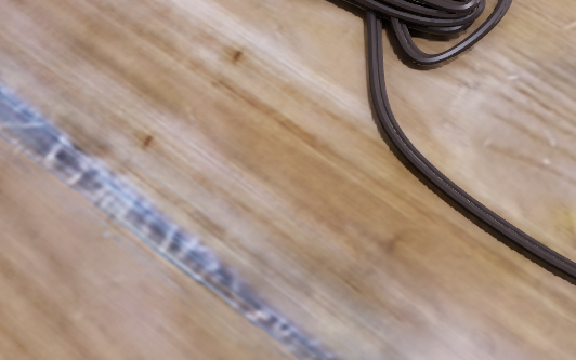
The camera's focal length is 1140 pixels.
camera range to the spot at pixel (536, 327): 37.9 centimetres
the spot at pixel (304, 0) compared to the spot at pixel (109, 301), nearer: the spot at pixel (109, 301)
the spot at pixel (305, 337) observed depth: 38.2 centimetres
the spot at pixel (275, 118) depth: 42.8 centimetres
